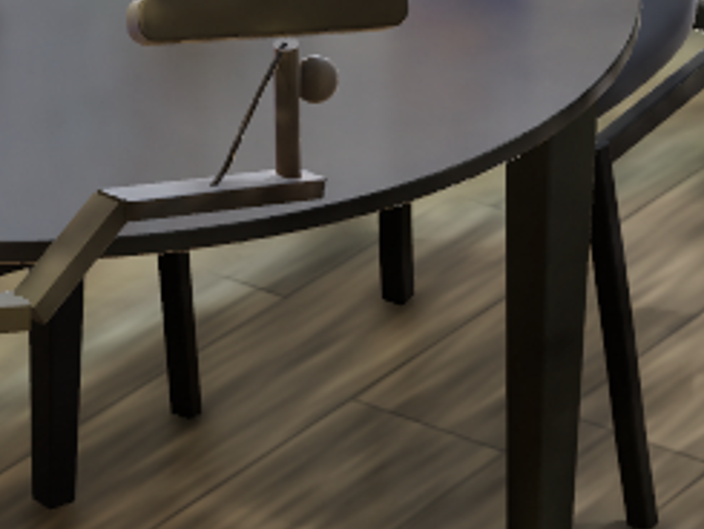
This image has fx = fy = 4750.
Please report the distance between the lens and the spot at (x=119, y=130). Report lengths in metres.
Maybe 3.51 metres.

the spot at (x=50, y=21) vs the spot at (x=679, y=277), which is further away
That's the spot at (x=679, y=277).

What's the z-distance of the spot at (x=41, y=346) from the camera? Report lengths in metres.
Approximately 4.48 metres.

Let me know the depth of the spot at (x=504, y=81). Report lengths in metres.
Estimated at 3.62 metres.

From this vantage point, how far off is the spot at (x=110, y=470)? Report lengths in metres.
Approximately 4.63 metres.

